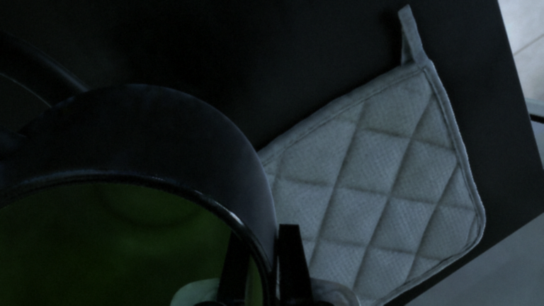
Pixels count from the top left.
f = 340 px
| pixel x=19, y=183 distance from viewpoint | 7.3 cm. |
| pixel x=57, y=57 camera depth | 21.5 cm. |
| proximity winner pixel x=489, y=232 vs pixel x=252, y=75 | Pixel x=252, y=75. |
